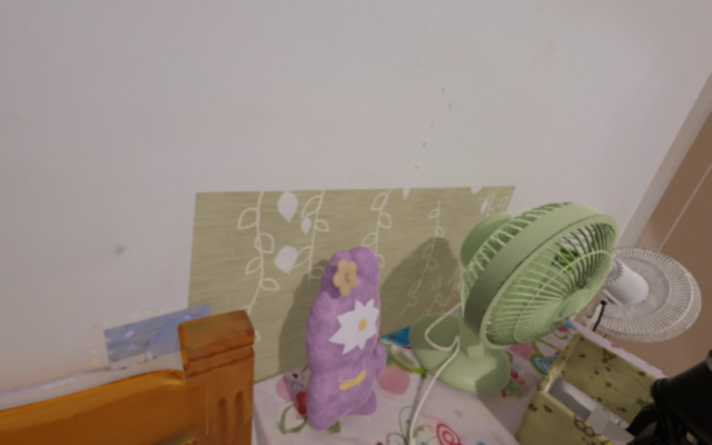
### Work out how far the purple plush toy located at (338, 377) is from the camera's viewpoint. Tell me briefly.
Roughly 14.6 inches from the viewpoint.

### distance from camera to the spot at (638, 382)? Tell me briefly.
18.0 inches, roughly.

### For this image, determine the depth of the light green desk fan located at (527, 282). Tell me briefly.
14.0 inches.

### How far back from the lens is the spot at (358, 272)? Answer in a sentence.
The depth is 15.5 inches.

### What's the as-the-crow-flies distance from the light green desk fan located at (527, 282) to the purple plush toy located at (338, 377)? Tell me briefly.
About 10.2 inches apart.

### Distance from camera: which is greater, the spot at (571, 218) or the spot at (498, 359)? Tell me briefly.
Looks like the spot at (498, 359).

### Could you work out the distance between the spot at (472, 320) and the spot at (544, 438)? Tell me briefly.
About 7.5 inches.

